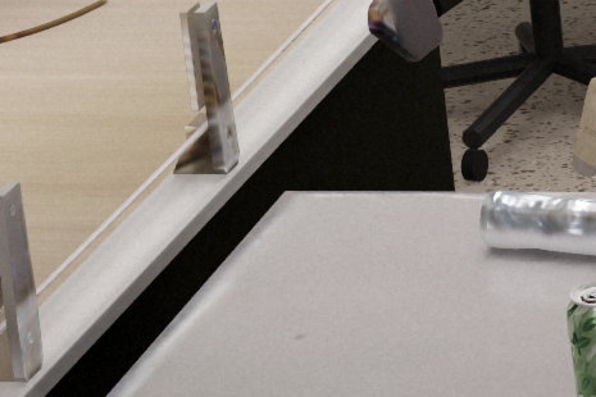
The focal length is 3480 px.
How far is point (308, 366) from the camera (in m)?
3.060
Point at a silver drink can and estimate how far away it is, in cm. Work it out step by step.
Location: (504, 220)
Opposite edges: (554, 250), (558, 198)
Apparent size = √((558 - 554)² + (250 - 198)²) = 52 px
True size ≈ 5.0 cm
Depth = focal length × true size / apparent size = 3480 × 5.0 / 52 = 334.6 cm
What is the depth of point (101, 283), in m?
3.330
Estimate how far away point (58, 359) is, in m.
3.165
